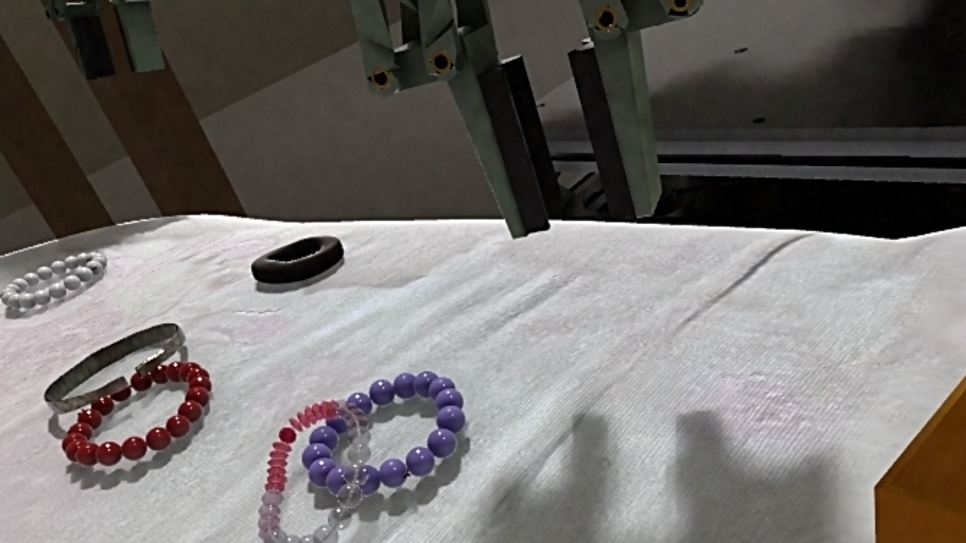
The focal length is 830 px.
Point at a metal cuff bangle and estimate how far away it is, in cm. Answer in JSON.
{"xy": [150, 337], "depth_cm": 40.3}
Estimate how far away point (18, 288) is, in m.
0.542
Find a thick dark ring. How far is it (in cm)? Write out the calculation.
Pixel: (288, 270)
Edges: (255, 278), (341, 244)
Size in pixels = √((341 − 255)² + (278 − 244)²) = 92 px
Actual size ≈ 4.8 cm
Distance = focal length × actual size ÷ size in pixels = 830 × 4.8 ÷ 92 = 43.3 cm
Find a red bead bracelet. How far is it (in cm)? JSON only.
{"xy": [197, 376], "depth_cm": 34.6}
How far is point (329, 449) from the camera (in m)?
0.281
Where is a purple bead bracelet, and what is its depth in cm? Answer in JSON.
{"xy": [396, 468], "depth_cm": 25.9}
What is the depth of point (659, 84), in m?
0.760
